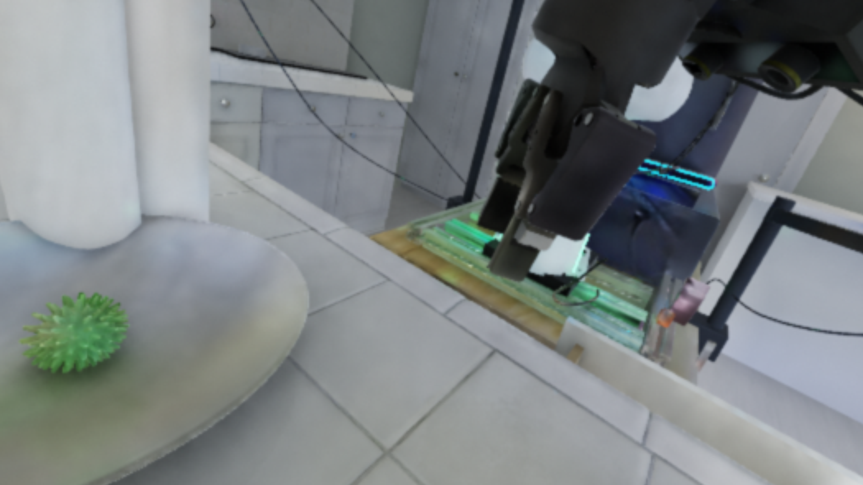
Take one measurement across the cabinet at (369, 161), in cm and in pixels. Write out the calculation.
Real size ≈ 60.0 cm
Opposite edges: (361, 223), (374, 126)
Apparent size = √((374 - 361)² + (223 - 126)²) = 98 px
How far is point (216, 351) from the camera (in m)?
0.210
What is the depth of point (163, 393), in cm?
18.2
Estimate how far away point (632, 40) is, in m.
0.163
